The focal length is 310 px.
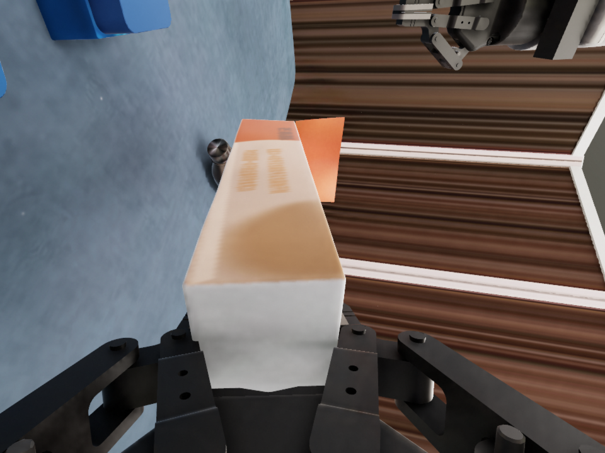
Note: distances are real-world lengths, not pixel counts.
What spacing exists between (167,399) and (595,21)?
1.621 feet

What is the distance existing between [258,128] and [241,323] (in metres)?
0.19

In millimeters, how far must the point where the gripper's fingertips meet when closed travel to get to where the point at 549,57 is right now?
421

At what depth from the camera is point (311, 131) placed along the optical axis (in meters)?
0.30

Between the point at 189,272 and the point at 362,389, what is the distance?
59mm

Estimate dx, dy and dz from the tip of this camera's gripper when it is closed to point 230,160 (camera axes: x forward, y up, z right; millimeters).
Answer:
(37, 83, -28)

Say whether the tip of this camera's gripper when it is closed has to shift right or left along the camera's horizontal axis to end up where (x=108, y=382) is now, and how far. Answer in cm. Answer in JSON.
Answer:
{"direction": "left", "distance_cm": 3.9}

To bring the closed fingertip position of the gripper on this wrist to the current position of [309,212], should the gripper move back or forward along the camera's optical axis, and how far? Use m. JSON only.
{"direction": "back", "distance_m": 0.019}

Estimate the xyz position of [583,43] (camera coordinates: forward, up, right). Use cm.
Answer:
(35.9, 19.5, 29.3)

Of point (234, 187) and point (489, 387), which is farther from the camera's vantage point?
point (234, 187)

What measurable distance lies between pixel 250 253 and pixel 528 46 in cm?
48.4

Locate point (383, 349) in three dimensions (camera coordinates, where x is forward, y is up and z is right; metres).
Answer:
(0.110, -0.042, 0.027)

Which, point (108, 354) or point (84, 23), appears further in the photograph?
point (84, 23)

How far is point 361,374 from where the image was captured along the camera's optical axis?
80 millimetres

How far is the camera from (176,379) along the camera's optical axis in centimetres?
7.5

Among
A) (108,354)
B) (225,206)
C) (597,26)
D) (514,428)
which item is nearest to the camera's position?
(514,428)

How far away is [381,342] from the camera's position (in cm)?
11.5

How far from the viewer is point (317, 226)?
12.1 centimetres

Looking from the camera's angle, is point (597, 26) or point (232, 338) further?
point (597, 26)

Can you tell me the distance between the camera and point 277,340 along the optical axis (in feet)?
0.34

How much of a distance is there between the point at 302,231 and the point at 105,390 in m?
0.08

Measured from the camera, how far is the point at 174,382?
74mm

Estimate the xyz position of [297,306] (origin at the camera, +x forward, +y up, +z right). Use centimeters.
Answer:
(9.8, -2.5, -0.2)

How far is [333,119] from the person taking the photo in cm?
29.5

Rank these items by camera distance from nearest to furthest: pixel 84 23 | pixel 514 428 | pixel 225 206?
pixel 514 428
pixel 225 206
pixel 84 23

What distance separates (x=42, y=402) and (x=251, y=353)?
5.8 centimetres

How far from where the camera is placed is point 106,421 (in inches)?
3.59
